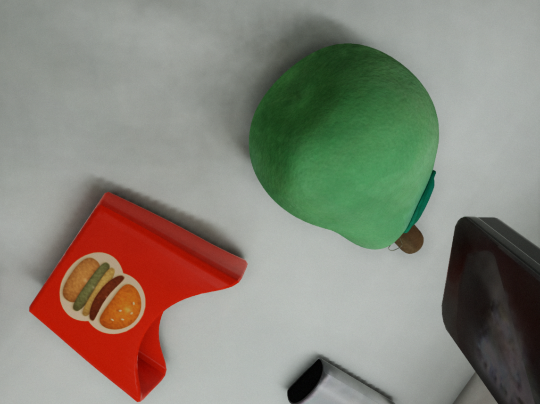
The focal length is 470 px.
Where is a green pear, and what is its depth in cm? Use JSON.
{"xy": [374, 143], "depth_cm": 13.8}
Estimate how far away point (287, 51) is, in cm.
18.5
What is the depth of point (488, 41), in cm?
18.7
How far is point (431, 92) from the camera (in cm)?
19.3
